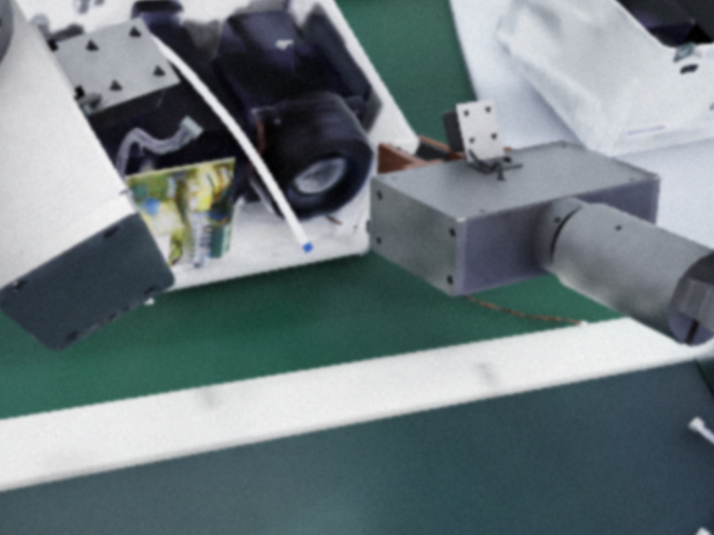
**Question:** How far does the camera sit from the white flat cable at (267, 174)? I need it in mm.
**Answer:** 799 millimetres

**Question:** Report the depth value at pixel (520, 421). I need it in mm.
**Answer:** 840 millimetres

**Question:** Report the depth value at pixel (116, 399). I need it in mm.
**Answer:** 763 millimetres

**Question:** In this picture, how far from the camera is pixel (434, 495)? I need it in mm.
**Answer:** 780 millimetres

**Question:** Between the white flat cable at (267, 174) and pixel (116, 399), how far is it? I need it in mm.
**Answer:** 163 millimetres

